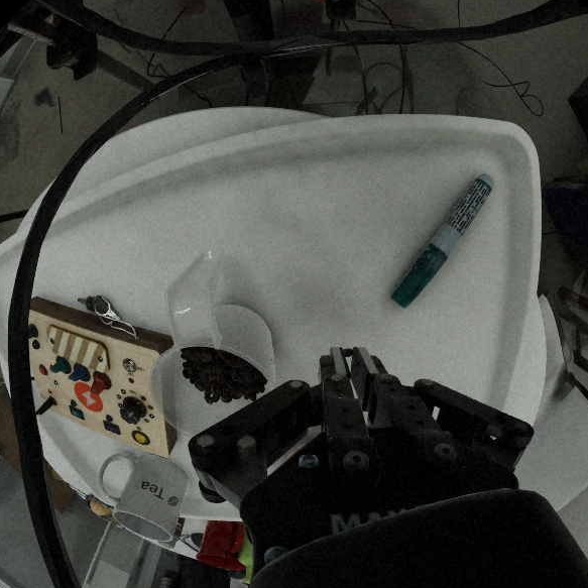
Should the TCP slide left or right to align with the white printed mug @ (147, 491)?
Looks like left.
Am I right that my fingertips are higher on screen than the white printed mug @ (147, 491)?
Yes.
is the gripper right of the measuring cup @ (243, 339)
yes
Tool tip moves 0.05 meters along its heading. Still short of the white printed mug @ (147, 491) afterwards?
no
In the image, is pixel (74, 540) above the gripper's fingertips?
No.
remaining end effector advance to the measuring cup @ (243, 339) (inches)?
Close to 0.4 inches.
